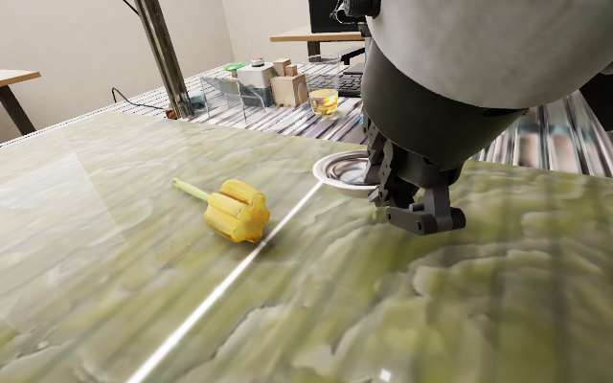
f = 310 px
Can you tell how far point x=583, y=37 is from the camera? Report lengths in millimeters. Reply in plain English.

Estimated at 76 mm.

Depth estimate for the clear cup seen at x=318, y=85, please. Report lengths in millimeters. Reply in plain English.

It's about 571 mm away.

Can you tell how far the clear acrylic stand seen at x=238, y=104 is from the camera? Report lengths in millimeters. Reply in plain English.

Looks like 598 mm.

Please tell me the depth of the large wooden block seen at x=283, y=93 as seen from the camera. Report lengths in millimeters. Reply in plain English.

Roughly 666 mm from the viewpoint.

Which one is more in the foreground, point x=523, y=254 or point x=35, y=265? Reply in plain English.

Closer: point x=523, y=254

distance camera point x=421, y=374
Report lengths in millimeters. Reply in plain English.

The camera is 202 mm from point x=421, y=374.

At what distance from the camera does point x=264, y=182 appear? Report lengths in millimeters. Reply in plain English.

It's 425 mm away.

